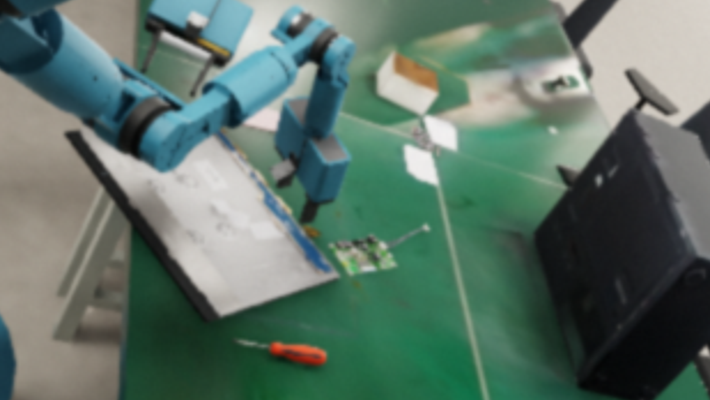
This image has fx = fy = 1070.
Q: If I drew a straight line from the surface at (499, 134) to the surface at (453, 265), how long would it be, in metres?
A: 0.56 m
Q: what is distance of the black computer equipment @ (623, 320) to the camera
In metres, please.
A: 1.83 m
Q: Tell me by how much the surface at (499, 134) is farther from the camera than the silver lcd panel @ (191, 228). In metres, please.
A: 0.72 m
